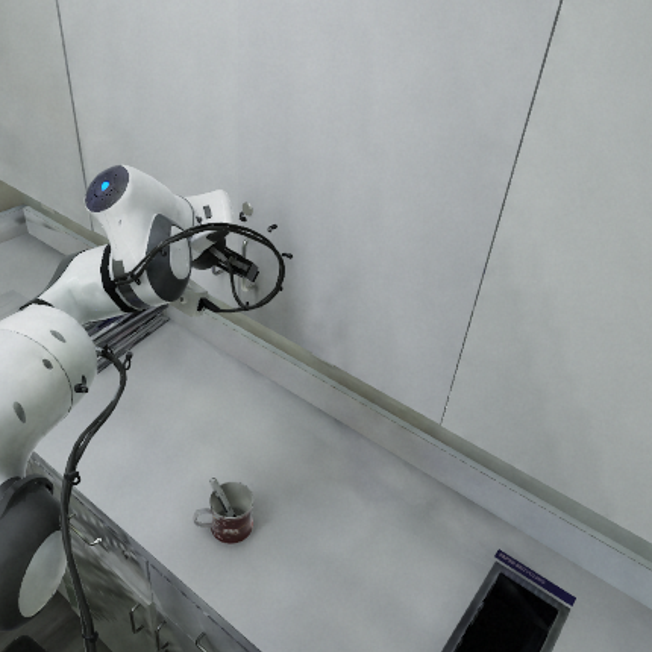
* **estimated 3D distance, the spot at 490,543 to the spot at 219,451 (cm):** 66.7
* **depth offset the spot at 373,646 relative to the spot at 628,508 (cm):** 33.1
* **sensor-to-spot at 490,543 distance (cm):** 138.5
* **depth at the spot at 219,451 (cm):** 152.2
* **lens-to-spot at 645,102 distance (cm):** 62.0
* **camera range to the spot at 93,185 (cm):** 76.6
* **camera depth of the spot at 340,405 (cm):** 161.1
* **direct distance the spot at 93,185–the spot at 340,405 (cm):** 98.5
